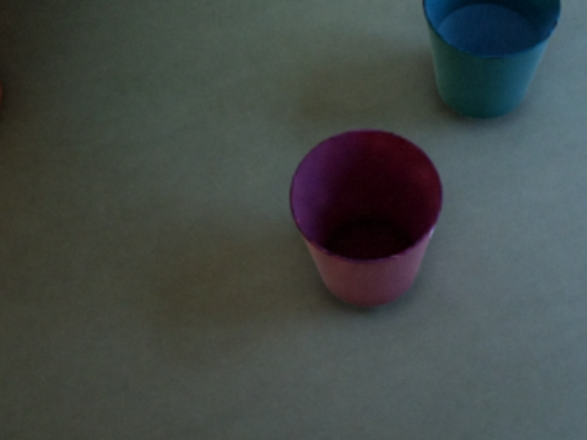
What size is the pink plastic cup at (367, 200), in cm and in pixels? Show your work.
True size ≈ 9.3 cm
Opposite edges: (336, 134), (409, 287)
Size in the image = √((409 - 336)² + (287 - 134)²) = 170 px
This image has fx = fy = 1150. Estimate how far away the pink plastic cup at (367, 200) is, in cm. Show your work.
Depth = focal length × true size / size in the image = 1150 × 9.3 / 170 = 62.9 cm
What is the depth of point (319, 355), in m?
0.612
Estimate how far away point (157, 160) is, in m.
0.669
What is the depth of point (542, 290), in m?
0.633
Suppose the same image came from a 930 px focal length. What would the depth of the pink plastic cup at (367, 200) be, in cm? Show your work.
Depth = focal length × true size / size in the image = 930 × 9.3 / 170 = 50.9 cm
